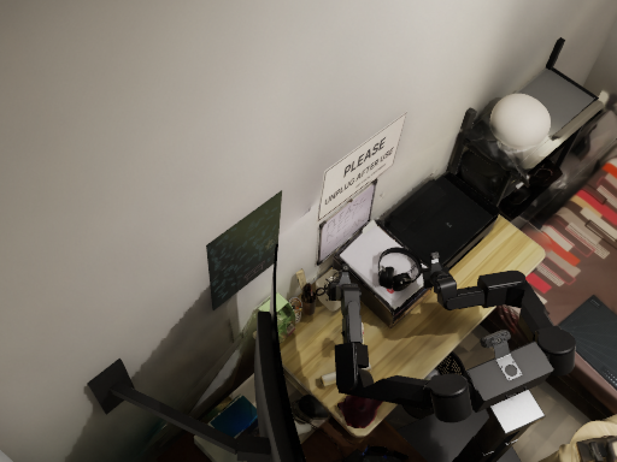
camera range to the whiteboard at (334, 227) (m) ... 2.81
camera range to the dark paper tray at (380, 302) (m) ... 2.84
camera range to the black headphones at (399, 282) (m) ... 2.81
camera range to the printed paper pack at (359, 255) (m) ... 2.92
camera range to the black printer at (457, 212) (m) ... 3.08
camera range to the white sphere at (533, 120) (m) ... 2.99
